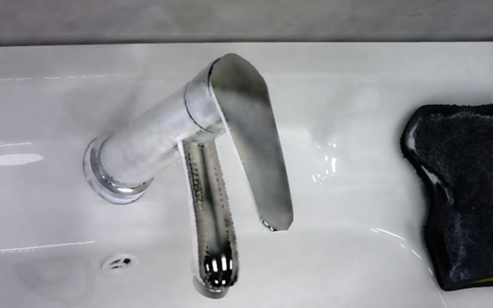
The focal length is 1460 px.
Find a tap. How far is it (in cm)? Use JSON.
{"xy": [239, 101], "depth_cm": 89.9}
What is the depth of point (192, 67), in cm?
104.1
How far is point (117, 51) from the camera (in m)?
1.020
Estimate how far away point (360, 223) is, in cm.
115.7
